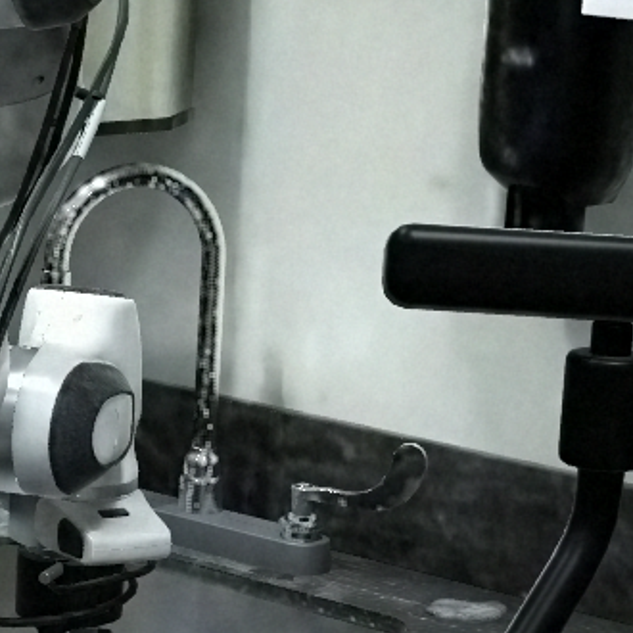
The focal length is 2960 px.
If I'm looking through this camera, how far away is the spot at (196, 4)? [metres] Number only. -> 2.37
Depth reading at the tap handle at pixel (399, 490)? [metres] Number only. -> 2.22
Out of the spot at (23, 215) and the tap spout at pixel (156, 175), which is closer in? -> spot at (23, 215)
Guess how far the spot at (2, 430) is from the lens. [metres] Number only. -> 1.91
What's the camera depth reading for the spot at (240, 630)? [metres] Number only. -> 2.24
